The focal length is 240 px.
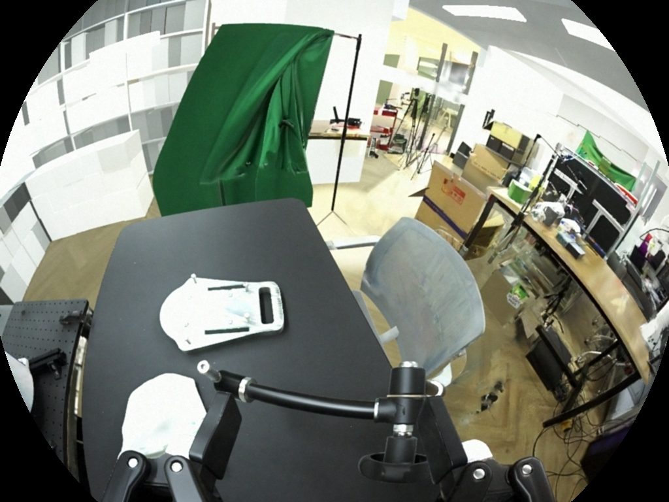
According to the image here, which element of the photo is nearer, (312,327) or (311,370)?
(311,370)

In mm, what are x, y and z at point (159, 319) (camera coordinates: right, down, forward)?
(-396, 154, 420)

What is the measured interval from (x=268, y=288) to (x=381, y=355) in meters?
0.287

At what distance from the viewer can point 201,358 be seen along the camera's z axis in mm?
385

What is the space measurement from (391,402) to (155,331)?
494 mm

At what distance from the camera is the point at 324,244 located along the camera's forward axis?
68.4 cm

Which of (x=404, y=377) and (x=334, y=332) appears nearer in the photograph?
(x=404, y=377)

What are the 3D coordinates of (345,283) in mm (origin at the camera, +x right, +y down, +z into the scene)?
(27, 80, 587)

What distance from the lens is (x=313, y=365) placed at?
42.1 cm

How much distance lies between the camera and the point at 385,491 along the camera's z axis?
0.809 feet

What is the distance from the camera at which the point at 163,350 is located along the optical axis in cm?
37.2

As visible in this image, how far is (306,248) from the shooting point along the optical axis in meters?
0.659

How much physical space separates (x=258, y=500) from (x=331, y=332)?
0.368 m

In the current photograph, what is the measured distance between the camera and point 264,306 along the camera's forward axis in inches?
19.81

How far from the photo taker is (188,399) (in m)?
0.303

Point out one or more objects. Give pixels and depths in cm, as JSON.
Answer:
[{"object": "whitish plate", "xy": [236, 307], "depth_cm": 46.5}]

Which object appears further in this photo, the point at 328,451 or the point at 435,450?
the point at 328,451

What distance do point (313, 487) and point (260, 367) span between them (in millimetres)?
247
